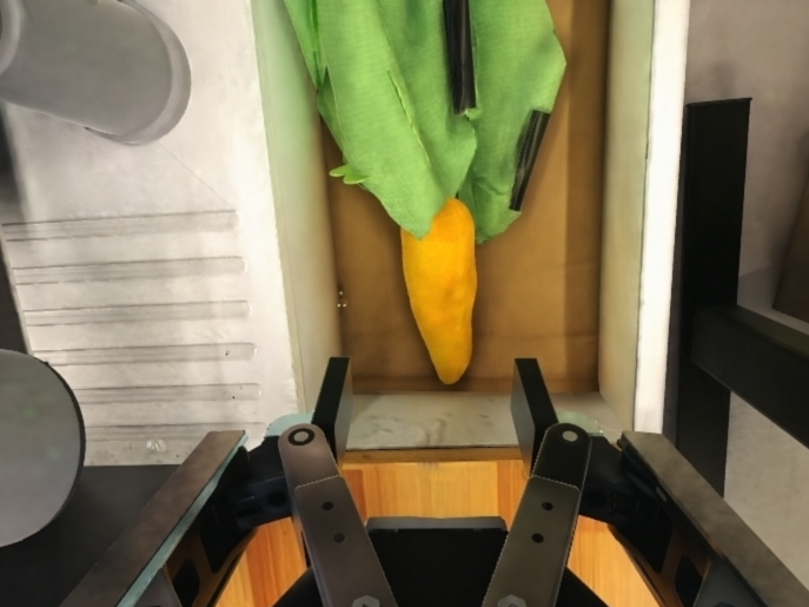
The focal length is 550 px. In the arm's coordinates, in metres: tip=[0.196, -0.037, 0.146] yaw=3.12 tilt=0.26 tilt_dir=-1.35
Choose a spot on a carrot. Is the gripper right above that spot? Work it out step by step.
Carrot: at (444, 248)
Where the gripper would land: (441, 317)
Offset right in the picture ≈ 0.002 m
Offset up in the picture ≈ 0.037 m
Picture right, in the arm's axes = (cos(yaw), sin(yaw)) = (cos(3.12), sin(3.12)) = (-1.000, 0.022)
Picture up, in the arm's axes = (-sin(yaw), cos(yaw)) = (-0.022, -1.000)
Move = offset right * picture right + offset up * picture up = 0.002 * (-1.000, 0.022) + 0.037 * (-0.022, -1.000) = (-0.003, -0.037) m
New position = tip + move = (0.196, -0.037) + (-0.003, -0.037) = (0.193, -0.074) m
Length of the move = sqrt((-0.003)^2 + (-0.037)^2) = 0.037 m
Lined up (within 0.02 m)? 0.037 >= 0.02, so no
